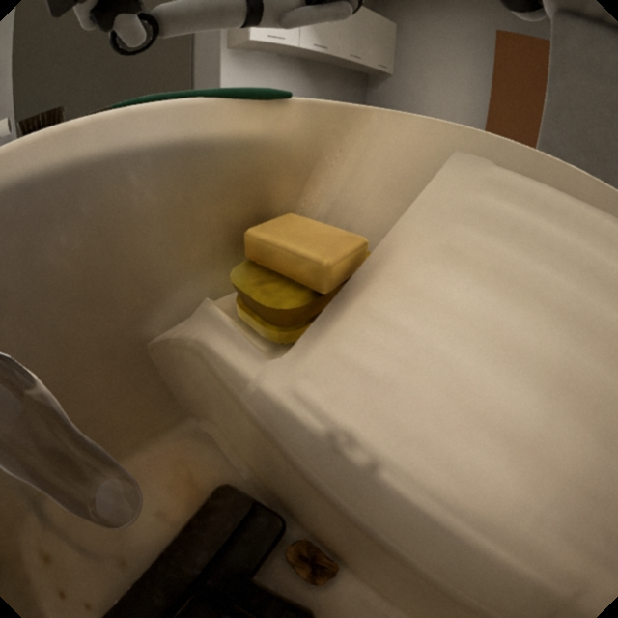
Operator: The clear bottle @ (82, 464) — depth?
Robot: 5 inches
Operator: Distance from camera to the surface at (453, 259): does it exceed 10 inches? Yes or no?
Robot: no
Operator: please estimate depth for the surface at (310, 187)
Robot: 9 inches
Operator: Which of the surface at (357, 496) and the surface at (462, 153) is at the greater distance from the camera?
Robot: the surface at (462, 153)
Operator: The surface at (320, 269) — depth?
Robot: 6 inches
